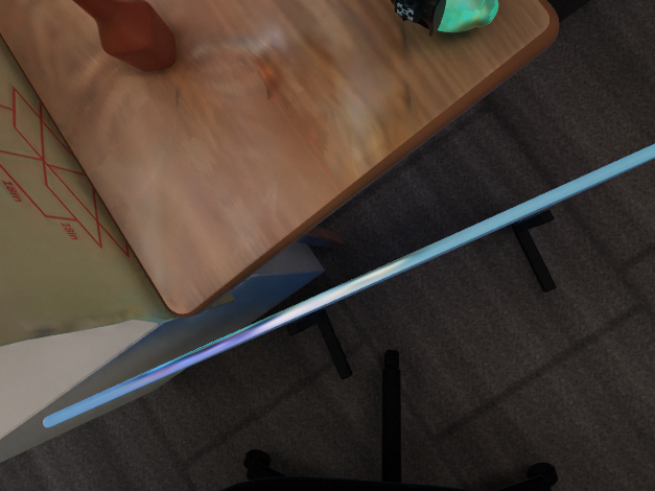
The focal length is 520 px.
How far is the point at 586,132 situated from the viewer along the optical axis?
1.043 metres

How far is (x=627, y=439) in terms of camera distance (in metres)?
1.011

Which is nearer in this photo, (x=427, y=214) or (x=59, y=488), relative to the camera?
(x=427, y=214)

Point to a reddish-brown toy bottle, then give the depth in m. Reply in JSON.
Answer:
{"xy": [138, 41], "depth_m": 0.339}

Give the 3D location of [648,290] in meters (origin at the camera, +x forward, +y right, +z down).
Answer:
(1.012, 0.632, 0.089)

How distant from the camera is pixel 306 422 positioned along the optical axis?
112.7 centimetres

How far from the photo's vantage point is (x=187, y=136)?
380mm

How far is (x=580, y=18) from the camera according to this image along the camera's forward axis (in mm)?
1052

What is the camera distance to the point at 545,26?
13.28 inches

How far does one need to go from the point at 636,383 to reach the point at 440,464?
0.417 metres

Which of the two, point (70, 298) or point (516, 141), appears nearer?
point (70, 298)

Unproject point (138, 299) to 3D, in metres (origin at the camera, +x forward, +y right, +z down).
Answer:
(0.365, -0.130, 0.037)

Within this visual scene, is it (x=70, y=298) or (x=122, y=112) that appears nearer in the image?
(x=70, y=298)

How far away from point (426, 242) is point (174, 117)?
0.785 metres

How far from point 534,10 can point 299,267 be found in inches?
23.61

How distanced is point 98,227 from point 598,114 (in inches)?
39.69

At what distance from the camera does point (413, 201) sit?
110.2 cm

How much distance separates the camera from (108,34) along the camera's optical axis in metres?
0.334
